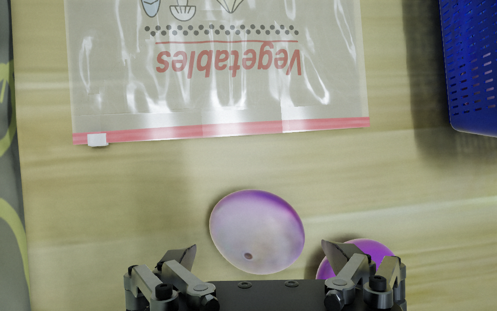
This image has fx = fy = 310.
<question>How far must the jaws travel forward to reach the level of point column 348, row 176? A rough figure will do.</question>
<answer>0.09 m</answer>
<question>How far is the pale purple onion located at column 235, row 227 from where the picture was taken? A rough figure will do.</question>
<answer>0.24 m</answer>
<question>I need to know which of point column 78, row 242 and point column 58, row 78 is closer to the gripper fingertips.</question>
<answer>point column 78, row 242</answer>
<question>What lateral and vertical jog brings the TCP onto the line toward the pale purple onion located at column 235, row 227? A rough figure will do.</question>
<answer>left 0.02 m and up 0.01 m</answer>
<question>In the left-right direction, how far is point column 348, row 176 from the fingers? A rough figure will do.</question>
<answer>right 0.10 m</answer>
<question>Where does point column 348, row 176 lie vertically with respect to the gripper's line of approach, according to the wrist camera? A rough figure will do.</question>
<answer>up 0.04 m</answer>
